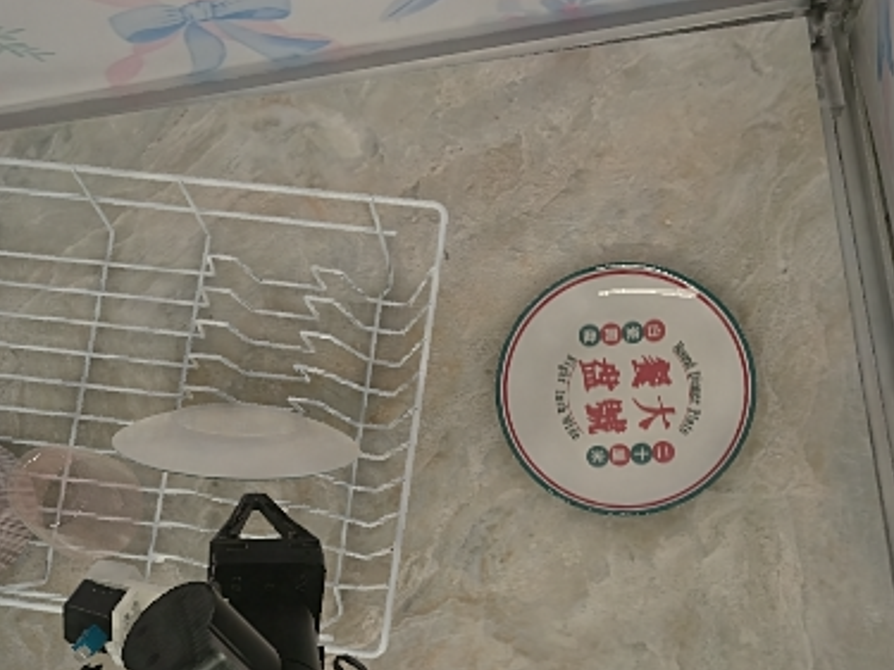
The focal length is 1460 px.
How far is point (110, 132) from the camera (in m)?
1.21
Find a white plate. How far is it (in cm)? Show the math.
Position in the image: (258, 432)
Endpoints: (112, 442), (355, 442)
Size in the image = 355 - 112 = 243 px
True size: about 17.4 cm
Depth = focal length * true size / size in the image = 1460 * 17.4 / 243 = 104.5 cm
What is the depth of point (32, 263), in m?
1.20
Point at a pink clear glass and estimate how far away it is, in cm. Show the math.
Position in the image: (60, 480)
Endpoints: (52, 545), (98, 453)
Size in the image = sqrt((98 - 52)^2 + (545 - 453)^2) = 103 px
True size: about 7.5 cm
Depth = focal length * true size / size in the image = 1460 * 7.5 / 103 = 106.3 cm
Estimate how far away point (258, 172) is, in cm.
119.1
